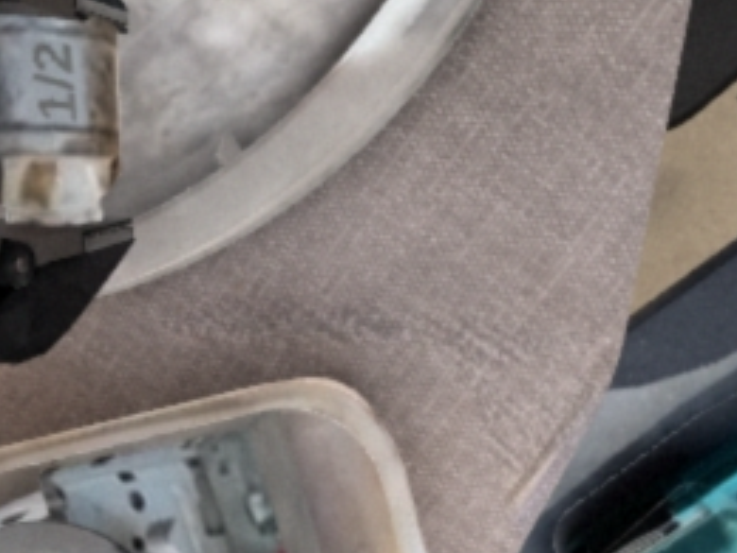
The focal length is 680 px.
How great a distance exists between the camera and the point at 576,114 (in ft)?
0.640

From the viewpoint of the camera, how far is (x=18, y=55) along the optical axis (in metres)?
0.132

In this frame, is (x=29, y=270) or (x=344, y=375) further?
(x=344, y=375)

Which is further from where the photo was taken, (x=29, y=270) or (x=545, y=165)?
(x=545, y=165)

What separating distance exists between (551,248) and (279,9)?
0.106m

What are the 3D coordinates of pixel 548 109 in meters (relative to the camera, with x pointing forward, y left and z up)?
(0.196, -0.053, 0.049)

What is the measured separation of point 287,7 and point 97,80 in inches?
2.77

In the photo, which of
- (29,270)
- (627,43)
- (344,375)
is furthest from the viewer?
(344,375)

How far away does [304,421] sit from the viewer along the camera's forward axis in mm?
226

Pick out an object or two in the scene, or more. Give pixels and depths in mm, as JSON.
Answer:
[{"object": "silver metal cylinder", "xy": [18, 134], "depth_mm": 134}]

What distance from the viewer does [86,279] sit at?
14.4 cm

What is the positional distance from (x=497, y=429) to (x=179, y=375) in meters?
0.105

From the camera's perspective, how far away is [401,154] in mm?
204

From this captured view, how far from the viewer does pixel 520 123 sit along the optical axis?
0.648 feet

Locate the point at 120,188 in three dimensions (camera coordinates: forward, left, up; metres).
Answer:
(0.210, 0.076, 0.028)

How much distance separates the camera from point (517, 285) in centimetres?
20.9

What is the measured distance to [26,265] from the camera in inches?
4.93

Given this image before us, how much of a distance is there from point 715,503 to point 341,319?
28.1cm
